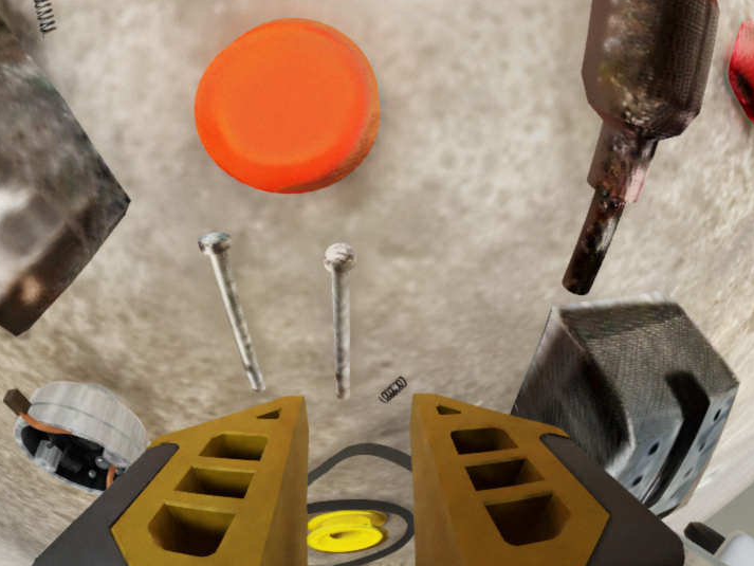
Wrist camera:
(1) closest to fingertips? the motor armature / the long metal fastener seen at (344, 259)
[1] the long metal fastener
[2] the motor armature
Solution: [1] the long metal fastener
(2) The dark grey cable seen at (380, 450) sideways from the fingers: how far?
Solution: Right 10 millimeters.
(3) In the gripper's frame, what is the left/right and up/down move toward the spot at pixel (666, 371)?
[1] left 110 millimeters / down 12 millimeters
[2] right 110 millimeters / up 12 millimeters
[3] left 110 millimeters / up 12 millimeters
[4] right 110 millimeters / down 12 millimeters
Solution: [4] right 110 millimeters / down 12 millimeters
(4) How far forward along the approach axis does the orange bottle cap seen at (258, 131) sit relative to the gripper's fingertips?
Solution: 12 millimeters.
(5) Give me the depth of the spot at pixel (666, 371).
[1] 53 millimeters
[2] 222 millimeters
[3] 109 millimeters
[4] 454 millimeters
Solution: [3] 109 millimeters
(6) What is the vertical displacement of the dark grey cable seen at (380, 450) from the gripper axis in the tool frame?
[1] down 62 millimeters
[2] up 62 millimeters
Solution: [1] down 62 millimeters
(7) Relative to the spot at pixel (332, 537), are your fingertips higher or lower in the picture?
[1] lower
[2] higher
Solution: [2] higher
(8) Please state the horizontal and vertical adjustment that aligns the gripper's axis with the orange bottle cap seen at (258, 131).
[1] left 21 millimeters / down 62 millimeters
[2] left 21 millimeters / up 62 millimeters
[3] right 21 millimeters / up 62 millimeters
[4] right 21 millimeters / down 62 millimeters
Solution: [2] left 21 millimeters / up 62 millimeters
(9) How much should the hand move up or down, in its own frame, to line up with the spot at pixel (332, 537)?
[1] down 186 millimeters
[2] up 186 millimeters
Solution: [1] down 186 millimeters
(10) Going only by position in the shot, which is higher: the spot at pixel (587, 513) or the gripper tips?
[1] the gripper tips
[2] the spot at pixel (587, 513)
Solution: [1] the gripper tips
